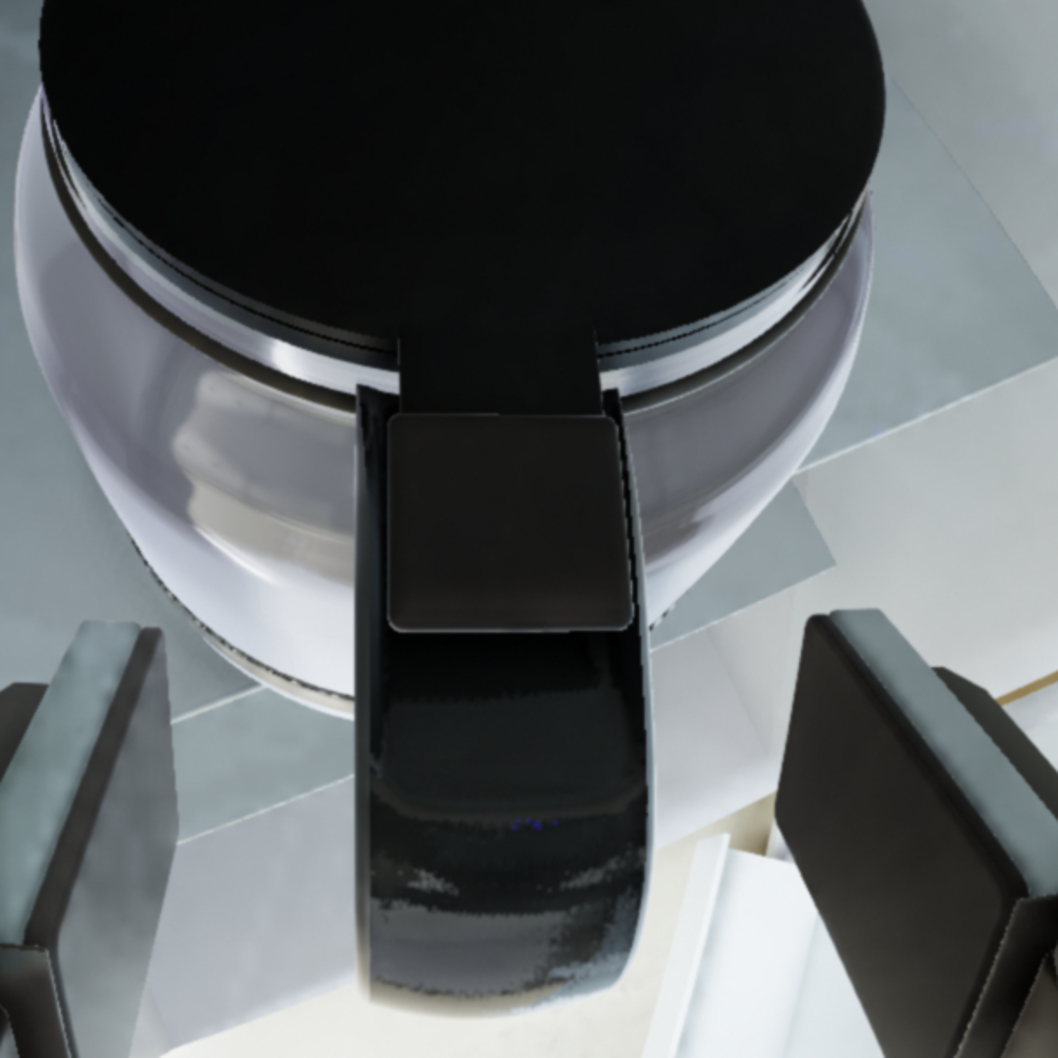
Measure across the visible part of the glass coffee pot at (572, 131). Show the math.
Physical span ≈ 11.2 cm
Edge pixels: (113, 506), (854, 358)
Span in the image = √((854 - 113)² + (506 - 358)²) = 756 px
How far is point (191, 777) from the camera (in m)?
0.464
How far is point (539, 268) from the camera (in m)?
0.117
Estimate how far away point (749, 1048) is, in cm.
54.6
